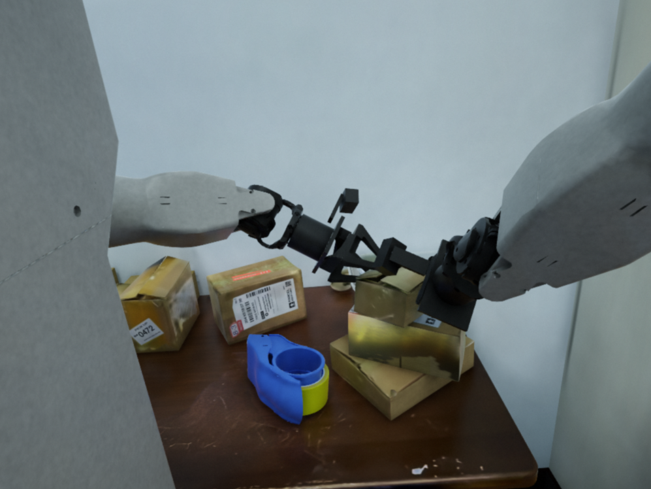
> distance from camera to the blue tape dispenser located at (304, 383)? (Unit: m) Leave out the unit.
0.621
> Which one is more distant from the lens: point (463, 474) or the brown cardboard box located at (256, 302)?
brown cardboard box located at (256, 302)
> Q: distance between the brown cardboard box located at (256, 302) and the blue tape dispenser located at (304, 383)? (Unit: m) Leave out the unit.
0.247
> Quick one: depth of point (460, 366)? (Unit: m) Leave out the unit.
0.607
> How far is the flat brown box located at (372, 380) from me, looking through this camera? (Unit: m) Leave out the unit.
0.629
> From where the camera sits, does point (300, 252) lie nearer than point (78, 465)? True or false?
false
